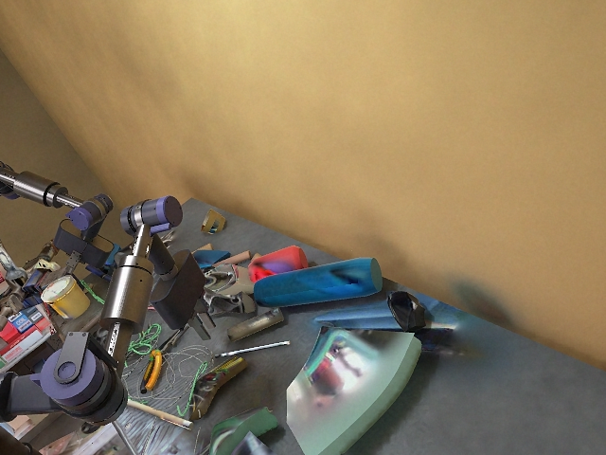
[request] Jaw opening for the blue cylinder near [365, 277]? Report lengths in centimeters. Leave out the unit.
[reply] 8.3
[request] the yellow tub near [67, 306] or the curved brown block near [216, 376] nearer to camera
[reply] curved brown block
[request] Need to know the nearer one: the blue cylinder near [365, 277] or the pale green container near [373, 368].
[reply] pale green container
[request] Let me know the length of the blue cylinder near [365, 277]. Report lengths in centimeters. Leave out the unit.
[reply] 31.1
